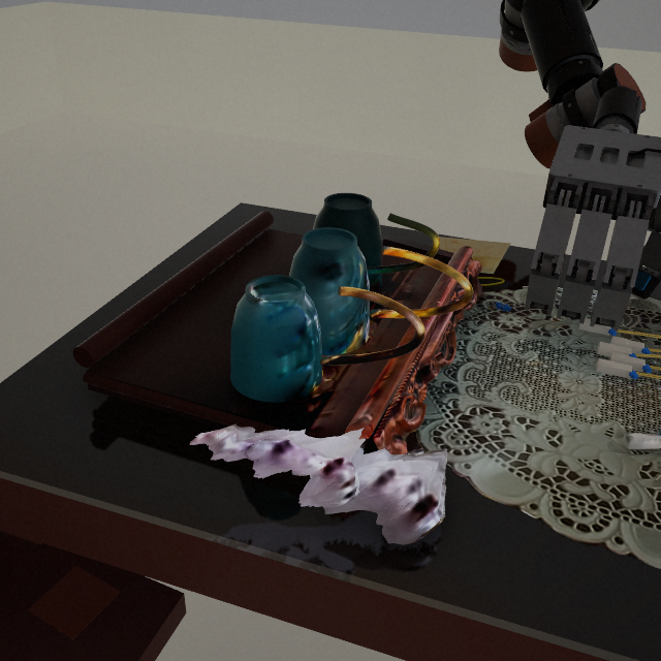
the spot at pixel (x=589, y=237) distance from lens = 63.3 cm
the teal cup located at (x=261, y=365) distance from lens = 53.4 cm
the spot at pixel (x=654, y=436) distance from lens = 56.1 cm
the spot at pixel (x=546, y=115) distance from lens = 88.3 cm
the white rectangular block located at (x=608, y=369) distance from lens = 64.9 cm
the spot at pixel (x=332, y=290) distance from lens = 58.1 cm
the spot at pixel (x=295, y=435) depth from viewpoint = 46.0 cm
